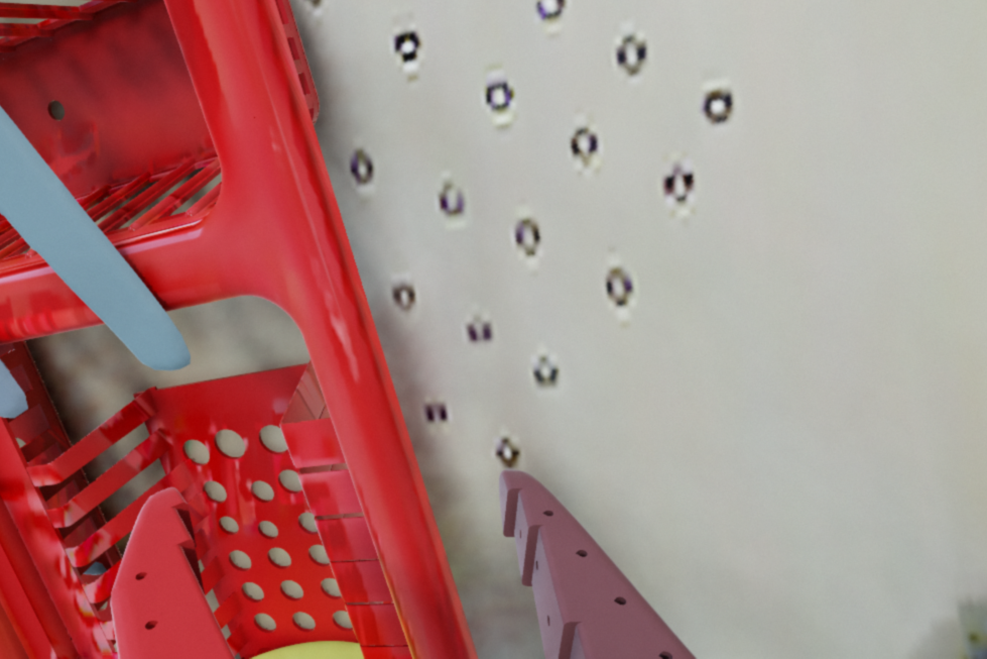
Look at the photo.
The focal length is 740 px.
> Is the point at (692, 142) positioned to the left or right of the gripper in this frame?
right
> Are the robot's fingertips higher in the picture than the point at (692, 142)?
no
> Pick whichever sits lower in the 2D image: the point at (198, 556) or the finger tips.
the point at (198, 556)
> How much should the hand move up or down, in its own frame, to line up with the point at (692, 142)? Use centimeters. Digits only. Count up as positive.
4.5
